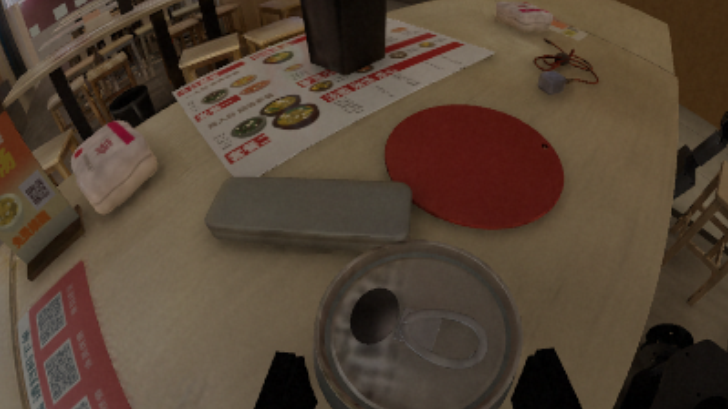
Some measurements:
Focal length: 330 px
<question>you're the gripper. is the red cable at (557, 84) less than 58 centimetres from your fingertips?</question>
<answer>Yes</answer>
<question>How far from the tips of my gripper is the grey long case at (252, 218)? [cm] Roughly is fine. Write numbers in words.</question>
<answer>Eighteen centimetres</answer>
<question>After going 68 centimetres forward, am I still short of the paper menu mat at (261, 130)?</question>
<answer>No</answer>
<question>Distance between end-effector fingertips and the menu stand card at (41, 216)? [cm] Roughly is fine. Write numbers in words.</question>
<answer>Forty centimetres</answer>
<question>need to line the fingers up with the paper menu mat at (261, 130), which way, left or right?</question>
<answer>Left</answer>
